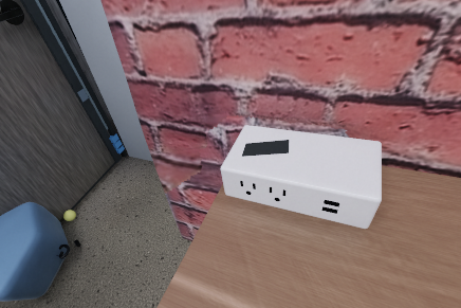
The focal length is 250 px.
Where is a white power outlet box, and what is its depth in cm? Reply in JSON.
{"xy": [280, 166], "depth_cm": 23.5}
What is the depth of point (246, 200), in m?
0.270
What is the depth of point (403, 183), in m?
0.255
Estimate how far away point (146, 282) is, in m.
1.177
